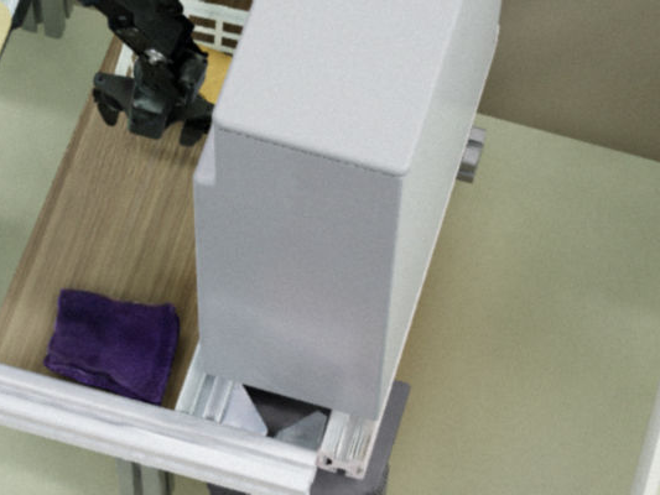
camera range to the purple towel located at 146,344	230 centimeters
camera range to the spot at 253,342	218 centimeters
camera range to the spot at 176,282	234 centimeters
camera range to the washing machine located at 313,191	192 centimeters
